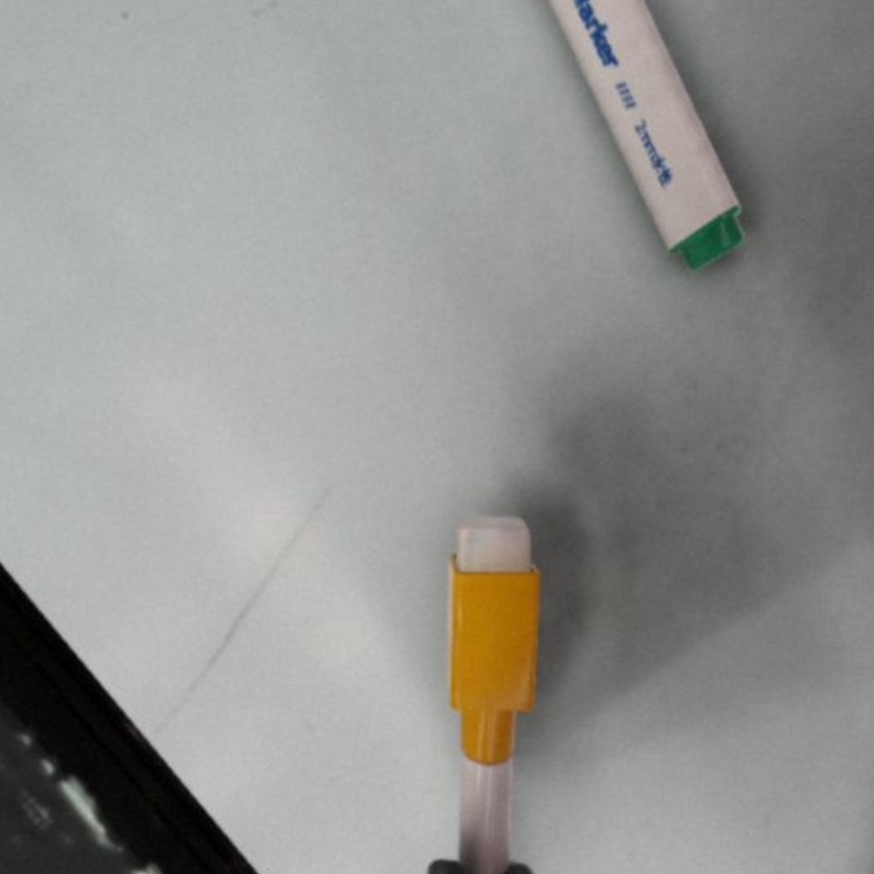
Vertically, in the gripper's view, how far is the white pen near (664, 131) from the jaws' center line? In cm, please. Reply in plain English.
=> From the hand camera's perspective, the white pen near (664, 131) is offset from the gripper centerline by 12.6 centimeters up.
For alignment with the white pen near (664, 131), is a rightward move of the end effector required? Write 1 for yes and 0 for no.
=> 1
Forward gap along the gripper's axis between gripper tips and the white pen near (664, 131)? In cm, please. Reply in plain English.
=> The approach-axis offset between the TCP and the white pen near (664, 131) is 3.9 centimeters.
